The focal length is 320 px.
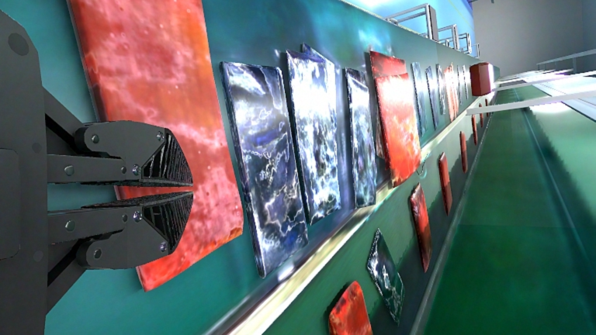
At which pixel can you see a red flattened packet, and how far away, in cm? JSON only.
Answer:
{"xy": [347, 320], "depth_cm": 40.5}

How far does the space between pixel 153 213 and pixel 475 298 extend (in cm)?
91.3

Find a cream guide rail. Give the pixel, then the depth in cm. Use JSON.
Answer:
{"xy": [281, 298], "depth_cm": 31.4}

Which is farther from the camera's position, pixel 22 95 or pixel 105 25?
pixel 105 25

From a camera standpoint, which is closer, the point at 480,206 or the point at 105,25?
the point at 105,25

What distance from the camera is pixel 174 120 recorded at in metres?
0.212

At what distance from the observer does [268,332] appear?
1.012ft

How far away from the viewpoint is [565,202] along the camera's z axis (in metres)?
1.281

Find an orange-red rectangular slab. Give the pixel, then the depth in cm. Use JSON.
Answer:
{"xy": [391, 118], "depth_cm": 59.0}

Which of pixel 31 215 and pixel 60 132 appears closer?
pixel 31 215

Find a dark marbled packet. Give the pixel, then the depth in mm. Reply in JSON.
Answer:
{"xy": [380, 275], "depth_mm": 543}

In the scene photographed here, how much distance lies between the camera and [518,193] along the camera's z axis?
1.462 metres

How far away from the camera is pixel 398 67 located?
2.220ft

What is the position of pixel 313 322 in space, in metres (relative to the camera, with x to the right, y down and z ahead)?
(0.019, 0.182, 0.376)

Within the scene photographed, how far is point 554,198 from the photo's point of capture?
1.338 metres

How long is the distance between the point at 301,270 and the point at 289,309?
41 mm

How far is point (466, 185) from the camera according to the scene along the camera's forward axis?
1.526 meters

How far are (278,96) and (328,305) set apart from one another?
265 mm

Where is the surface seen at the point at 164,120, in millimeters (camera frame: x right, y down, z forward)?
(-86, -30, 206)

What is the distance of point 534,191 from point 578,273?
2.347ft

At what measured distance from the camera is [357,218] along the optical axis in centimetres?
47.4
